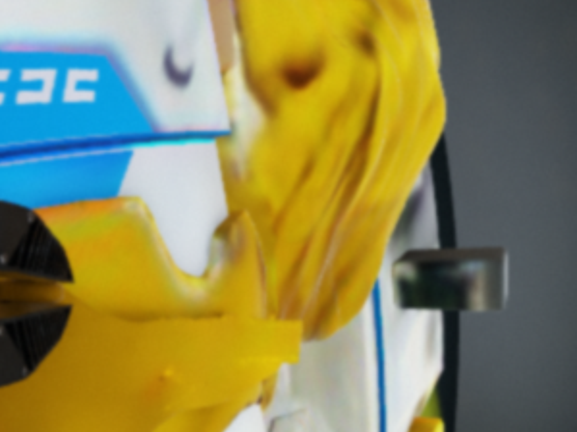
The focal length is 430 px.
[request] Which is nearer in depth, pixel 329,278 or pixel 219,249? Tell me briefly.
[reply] Pixel 219,249, I think.
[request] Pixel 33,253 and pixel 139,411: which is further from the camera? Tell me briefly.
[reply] Looks like pixel 139,411.
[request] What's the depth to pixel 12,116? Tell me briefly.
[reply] Depth: 19.4 cm.
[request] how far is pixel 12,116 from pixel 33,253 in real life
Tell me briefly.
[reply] Around 11.0 cm.
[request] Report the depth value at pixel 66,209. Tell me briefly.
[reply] It's roughly 22.2 cm from the lens.
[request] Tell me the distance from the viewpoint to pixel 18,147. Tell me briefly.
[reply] Around 19.7 cm.
